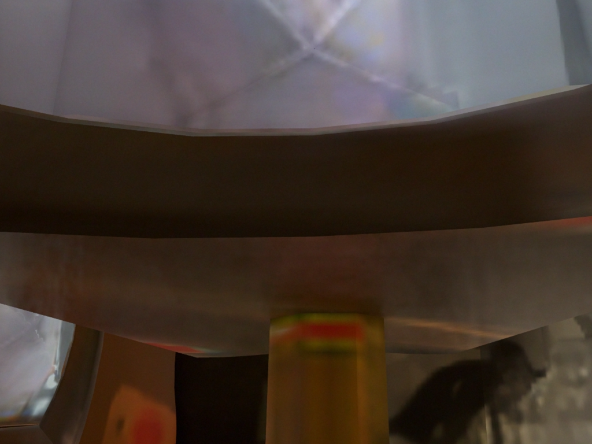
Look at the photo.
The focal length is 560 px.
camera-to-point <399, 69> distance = 8.0 cm
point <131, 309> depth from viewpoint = 7.7 cm
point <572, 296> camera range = 7.1 cm
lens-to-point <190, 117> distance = 7.7 cm
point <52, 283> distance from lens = 6.1 cm
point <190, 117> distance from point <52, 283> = 2.9 cm
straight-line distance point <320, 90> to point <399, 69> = 1.2 cm
